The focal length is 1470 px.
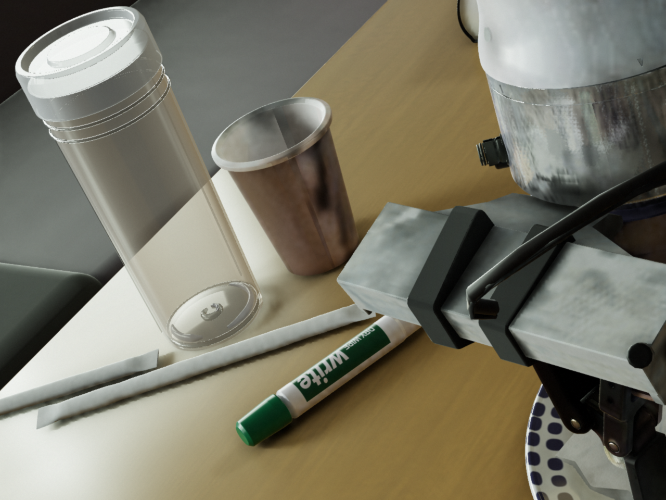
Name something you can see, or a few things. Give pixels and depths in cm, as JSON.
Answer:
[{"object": "brown cup", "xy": [307, 225], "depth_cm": 87.9}, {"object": "clear container", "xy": [178, 215], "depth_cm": 82.9}, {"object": "wrapped straw", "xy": [275, 338], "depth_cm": 85.1}, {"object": "green marker", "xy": [269, 417], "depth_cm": 77.8}]

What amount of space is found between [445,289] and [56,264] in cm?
127.8

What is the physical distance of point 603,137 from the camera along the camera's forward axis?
1.587ft

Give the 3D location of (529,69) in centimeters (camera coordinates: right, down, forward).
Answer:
(6.5, -5.9, 48.3)

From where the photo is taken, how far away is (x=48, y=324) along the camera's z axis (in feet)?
5.22

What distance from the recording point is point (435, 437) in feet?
2.43

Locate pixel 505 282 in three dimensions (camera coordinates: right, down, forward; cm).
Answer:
(5.6, 1.0, 47.3)

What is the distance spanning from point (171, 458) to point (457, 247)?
36.0cm

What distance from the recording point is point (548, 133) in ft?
1.62

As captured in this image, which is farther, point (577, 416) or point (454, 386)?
point (454, 386)

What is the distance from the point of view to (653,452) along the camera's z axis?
61.6cm

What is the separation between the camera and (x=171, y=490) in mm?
781

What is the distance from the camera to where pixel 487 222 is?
494 mm

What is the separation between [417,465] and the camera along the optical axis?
2.392ft

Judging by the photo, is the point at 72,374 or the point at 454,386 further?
the point at 72,374

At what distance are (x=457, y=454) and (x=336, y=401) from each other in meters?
0.09

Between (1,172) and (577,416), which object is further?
(1,172)

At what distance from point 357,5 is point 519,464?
1.38 meters
